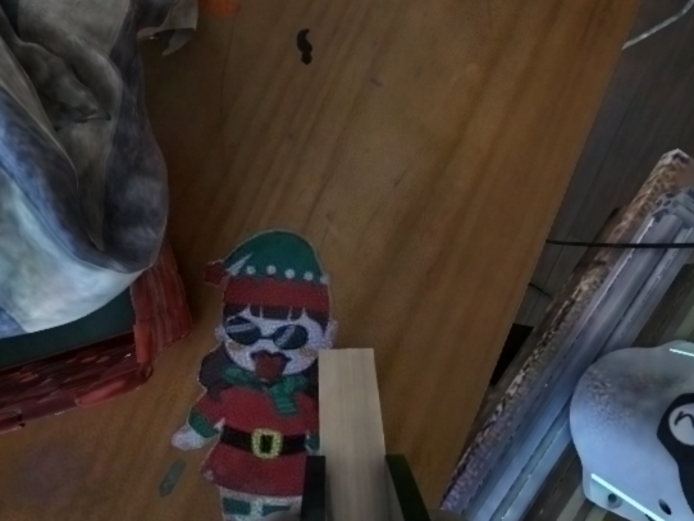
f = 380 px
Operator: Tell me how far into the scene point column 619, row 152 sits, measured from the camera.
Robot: The camera depth at point column 619, row 152 is 1229 millimeters.
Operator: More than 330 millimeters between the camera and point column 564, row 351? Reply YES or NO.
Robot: YES.
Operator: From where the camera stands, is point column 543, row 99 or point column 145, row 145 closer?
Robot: Of point column 543, row 99 and point column 145, row 145, the camera is closer to point column 145, row 145.
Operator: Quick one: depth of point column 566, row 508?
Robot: Point column 566, row 508 is at a depth of 401 millimeters.
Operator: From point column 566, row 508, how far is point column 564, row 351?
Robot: The straight-line distance between point column 566, row 508 and point column 564, row 351 is 154 millimeters.
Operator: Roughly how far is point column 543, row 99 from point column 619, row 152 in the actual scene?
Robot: The estimated distance from point column 619, row 152 to point column 543, row 99 is 1260 millimeters.
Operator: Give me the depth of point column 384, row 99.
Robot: Point column 384, row 99 has a depth from the camera of 215 millimeters.
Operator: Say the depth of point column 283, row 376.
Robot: The z-distance from the camera to point column 283, row 376 is 201 millimeters.
